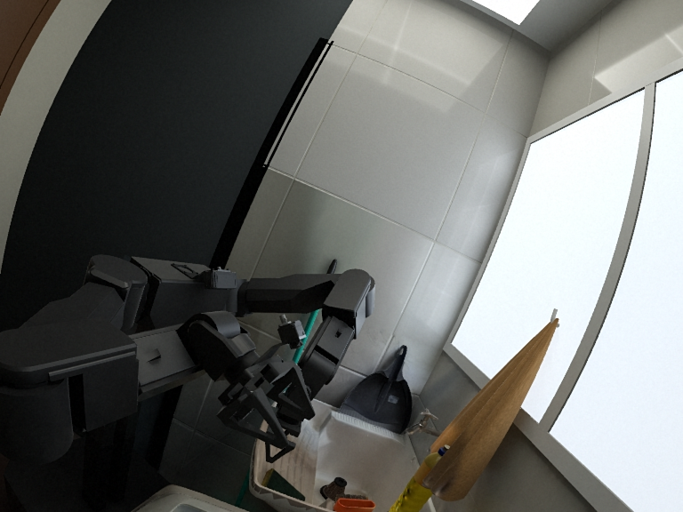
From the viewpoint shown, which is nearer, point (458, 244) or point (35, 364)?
point (35, 364)

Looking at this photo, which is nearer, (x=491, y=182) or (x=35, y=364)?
(x=35, y=364)

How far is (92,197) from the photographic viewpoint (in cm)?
117.5

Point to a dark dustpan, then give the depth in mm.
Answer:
(380, 388), 1185 mm

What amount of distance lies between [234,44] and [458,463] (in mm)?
1515

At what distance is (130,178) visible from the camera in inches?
46.22

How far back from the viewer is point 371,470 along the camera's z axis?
108.9 centimetres

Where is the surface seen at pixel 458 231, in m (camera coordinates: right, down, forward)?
(0.416, -0.087, 1.187)

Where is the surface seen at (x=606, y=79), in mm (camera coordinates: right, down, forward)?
(769, -511, 706)

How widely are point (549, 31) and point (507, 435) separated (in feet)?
4.837

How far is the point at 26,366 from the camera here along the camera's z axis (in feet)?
0.650

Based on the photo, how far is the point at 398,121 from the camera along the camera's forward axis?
3.833ft

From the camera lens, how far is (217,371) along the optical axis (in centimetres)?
41.2

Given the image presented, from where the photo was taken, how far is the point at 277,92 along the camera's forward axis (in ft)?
3.828

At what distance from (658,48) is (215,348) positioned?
3.693 ft

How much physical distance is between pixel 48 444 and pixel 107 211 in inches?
48.66

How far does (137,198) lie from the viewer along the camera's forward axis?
1178 millimetres
